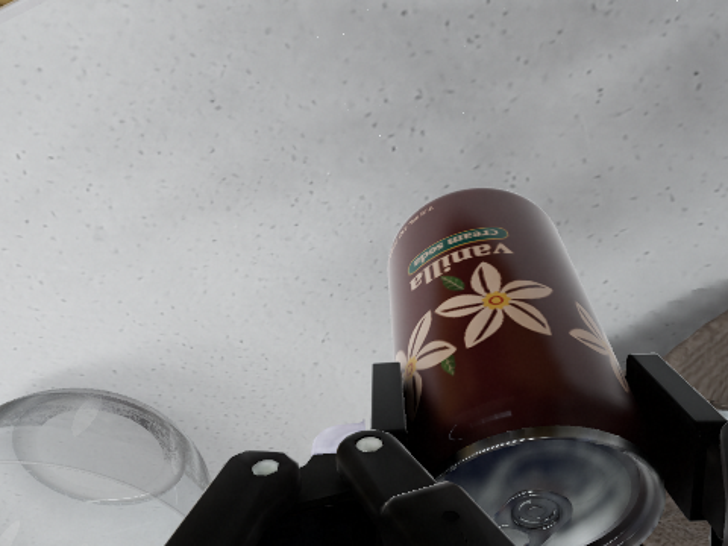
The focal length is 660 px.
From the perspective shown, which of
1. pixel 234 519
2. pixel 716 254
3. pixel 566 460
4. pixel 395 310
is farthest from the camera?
pixel 716 254

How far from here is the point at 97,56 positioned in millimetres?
311

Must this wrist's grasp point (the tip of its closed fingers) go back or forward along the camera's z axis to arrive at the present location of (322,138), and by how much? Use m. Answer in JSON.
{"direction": "forward", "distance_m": 0.168}

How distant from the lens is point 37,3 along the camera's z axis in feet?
0.976

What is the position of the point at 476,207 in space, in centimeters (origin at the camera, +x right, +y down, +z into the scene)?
(3.3, -1.9, 19.4)

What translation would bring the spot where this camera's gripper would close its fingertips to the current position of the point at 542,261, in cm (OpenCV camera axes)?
(1.0, -3.2, 0.5)

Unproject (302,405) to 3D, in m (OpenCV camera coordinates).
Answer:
(-0.042, 0.090, 0.449)

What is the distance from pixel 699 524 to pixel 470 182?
0.243 metres

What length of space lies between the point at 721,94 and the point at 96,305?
0.360 metres

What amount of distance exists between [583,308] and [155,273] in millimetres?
281

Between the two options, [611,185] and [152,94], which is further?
[611,185]

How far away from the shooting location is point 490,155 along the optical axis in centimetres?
34.3

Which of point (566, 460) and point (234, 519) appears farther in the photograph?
point (566, 460)

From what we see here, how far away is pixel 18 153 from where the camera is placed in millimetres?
340

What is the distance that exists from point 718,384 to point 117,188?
32.9 cm

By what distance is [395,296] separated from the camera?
0.193m

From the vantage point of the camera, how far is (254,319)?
40.5cm

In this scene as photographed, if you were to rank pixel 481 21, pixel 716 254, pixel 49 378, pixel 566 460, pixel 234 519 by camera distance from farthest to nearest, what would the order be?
pixel 49 378
pixel 716 254
pixel 481 21
pixel 566 460
pixel 234 519

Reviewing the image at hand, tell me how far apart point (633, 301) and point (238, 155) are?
24.7 centimetres

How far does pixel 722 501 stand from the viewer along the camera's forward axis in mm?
121

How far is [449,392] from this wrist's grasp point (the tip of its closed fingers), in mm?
32

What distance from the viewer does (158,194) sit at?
0.354 m

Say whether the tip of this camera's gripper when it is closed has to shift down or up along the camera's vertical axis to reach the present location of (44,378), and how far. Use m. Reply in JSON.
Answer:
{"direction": "down", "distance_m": 0.039}

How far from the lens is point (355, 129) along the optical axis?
0.334m

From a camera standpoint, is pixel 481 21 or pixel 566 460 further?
pixel 481 21

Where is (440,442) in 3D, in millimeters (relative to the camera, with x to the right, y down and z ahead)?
(16, 35, 138)

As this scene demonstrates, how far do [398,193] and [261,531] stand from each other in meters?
0.268
